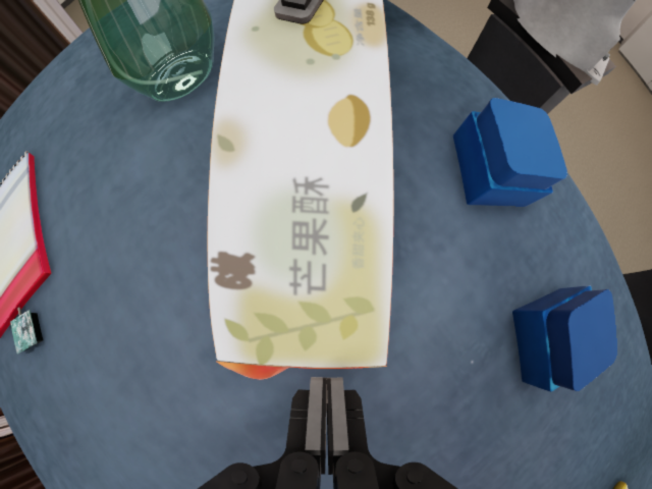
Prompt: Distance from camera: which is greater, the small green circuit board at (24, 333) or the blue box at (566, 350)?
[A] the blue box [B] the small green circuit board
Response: [B] the small green circuit board

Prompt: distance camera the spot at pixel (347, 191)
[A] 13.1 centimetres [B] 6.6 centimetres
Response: [A] 13.1 centimetres

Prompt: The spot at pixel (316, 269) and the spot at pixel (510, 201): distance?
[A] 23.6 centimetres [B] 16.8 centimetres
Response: [B] 16.8 centimetres

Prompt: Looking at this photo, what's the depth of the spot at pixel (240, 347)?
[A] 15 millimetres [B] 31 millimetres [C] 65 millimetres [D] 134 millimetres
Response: [D] 134 millimetres

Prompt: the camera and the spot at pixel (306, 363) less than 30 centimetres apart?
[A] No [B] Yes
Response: [B] Yes

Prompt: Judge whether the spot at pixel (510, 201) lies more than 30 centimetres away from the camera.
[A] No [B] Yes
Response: [A] No

